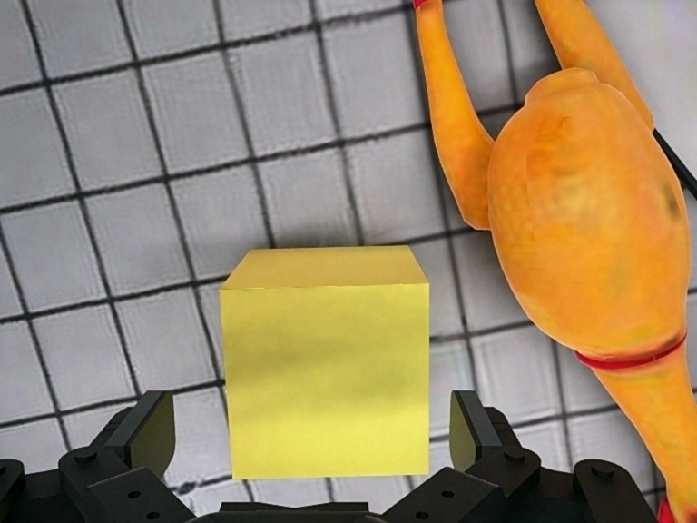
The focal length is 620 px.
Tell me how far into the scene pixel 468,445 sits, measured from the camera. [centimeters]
16.1
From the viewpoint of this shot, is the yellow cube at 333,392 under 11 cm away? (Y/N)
N
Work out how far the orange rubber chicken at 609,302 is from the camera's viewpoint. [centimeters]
22.1
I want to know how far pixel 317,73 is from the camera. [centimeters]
26.1
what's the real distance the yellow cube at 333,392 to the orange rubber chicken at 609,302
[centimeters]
10.3
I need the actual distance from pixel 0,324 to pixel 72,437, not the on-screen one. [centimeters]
6.2
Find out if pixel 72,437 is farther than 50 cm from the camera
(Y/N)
N
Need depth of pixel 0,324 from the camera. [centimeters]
28.5
